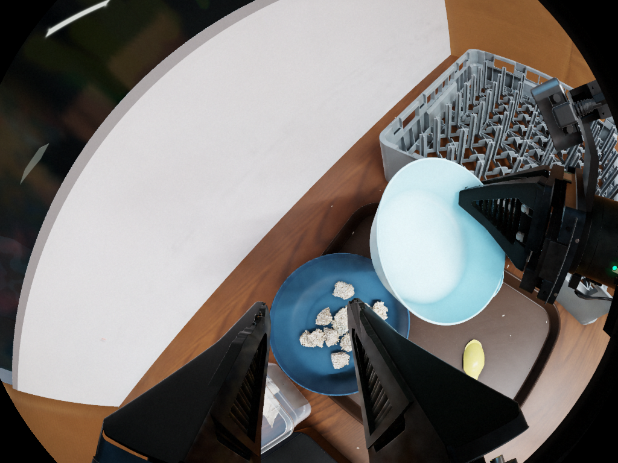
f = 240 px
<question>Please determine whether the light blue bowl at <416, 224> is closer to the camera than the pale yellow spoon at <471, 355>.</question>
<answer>Yes.</answer>
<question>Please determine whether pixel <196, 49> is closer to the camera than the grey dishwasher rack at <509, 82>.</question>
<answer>Yes.</answer>
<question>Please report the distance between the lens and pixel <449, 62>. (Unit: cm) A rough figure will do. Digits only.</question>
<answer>54</answer>
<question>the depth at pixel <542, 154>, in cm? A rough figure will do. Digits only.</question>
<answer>30</answer>
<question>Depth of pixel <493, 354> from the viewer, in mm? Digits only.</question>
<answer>228</answer>
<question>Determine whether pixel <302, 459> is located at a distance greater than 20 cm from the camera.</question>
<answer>Yes.</answer>
